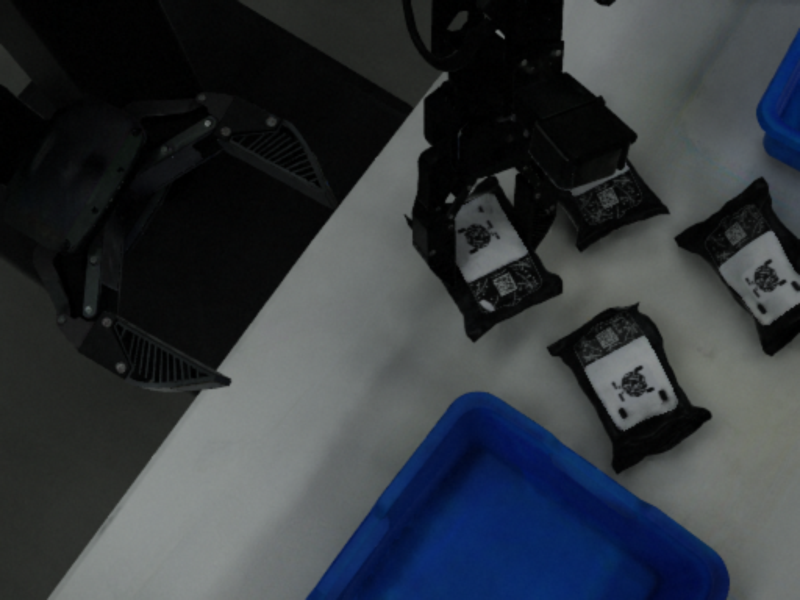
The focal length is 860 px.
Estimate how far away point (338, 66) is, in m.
1.394
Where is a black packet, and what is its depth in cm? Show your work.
Location: (607, 355)
Opposite edges: (587, 322), (668, 451)
Size in the image = √((668 - 587)² + (451 - 322)²) = 152 px
Actual size ≈ 12.1 cm
Distance = focal length · actual size / size in the image = 860 · 12.1 / 152 = 68.5 cm
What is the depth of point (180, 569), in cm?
69.7
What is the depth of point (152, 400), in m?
1.517
